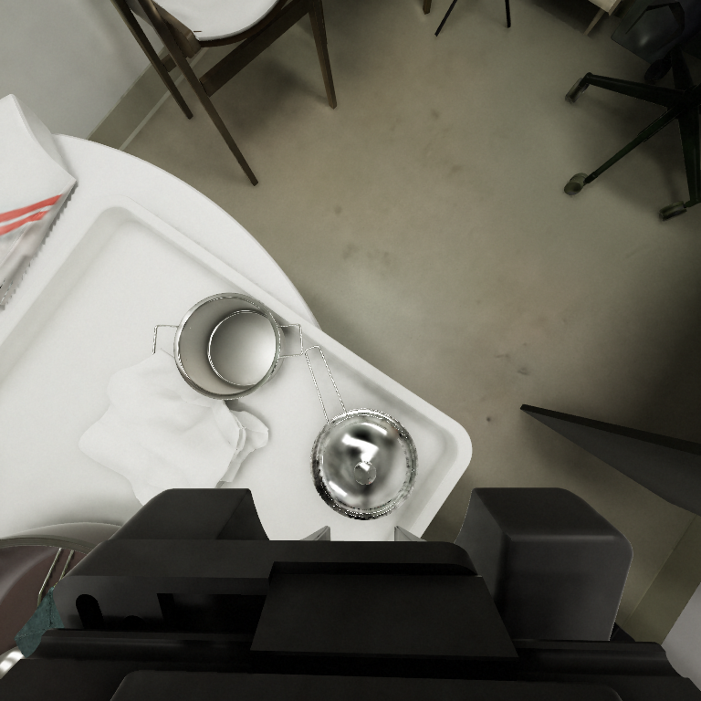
Query: Give me the depth of the office chair at 683,96.
(1) 70.0 inches
(2) 33.3 inches
(3) 147.3 inches
Result: 2
Query: How far does the camera sit from the armchair at 200,31?
(1) 38.8 inches
(2) 23.4 inches
(3) 8.5 inches
(4) 14.1 inches
Result: 2
Query: Between the surface at 420,378 and the surface at 36,122, what's closest to the camera?
(1) the surface at 420,378
(2) the surface at 36,122
Result: 2
Query: Who's farther from the camera here, the surface at 380,13 or the steel pot at 232,339?
(1) the surface at 380,13
(2) the steel pot at 232,339
Result: 1
